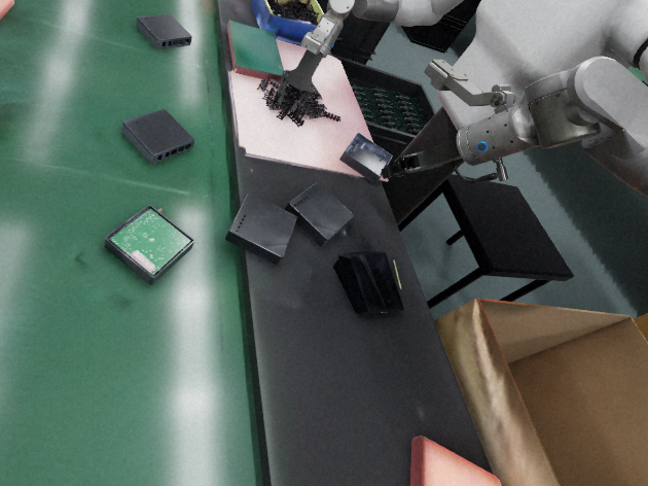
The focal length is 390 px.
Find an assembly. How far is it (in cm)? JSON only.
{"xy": [113, 250], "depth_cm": 67.1}
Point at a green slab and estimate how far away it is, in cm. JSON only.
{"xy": [256, 58], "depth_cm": 109.0}
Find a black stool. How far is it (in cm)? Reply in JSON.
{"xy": [499, 215], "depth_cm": 164.5}
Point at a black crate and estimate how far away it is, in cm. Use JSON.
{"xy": [395, 82], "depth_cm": 180.7}
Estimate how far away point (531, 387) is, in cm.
107.3
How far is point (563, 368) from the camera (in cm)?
100.6
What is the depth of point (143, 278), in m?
0.672
